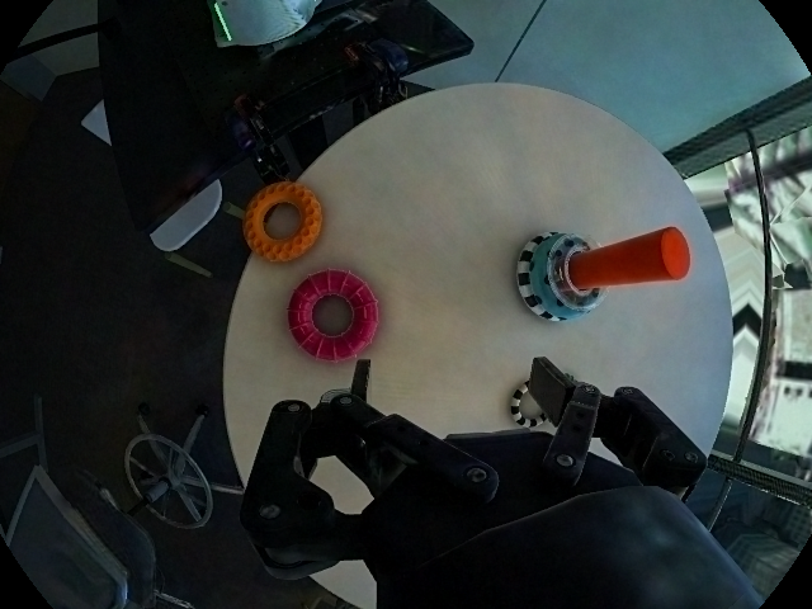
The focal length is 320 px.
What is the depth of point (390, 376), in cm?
34.1
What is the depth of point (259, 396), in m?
0.32
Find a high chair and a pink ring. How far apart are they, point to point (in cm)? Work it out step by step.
High chair: pixel (116, 520), depth ≈ 54.0 cm
Pink ring: pixel (312, 291), depth ≈ 30.8 cm
Offset in the image plane ≈ 106.9 cm
Depth offset = 54.0 - 30.8 = 23.2 cm
Total distance = sqrt(offset in the image plane^2 + depth offset^2) = sqrt(106.9^2 + 23.2^2) = 109.4 cm
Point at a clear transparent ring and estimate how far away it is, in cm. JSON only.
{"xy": [593, 301], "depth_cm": 29.3}
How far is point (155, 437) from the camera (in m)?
1.01
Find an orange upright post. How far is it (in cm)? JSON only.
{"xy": [603, 268], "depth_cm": 24.5}
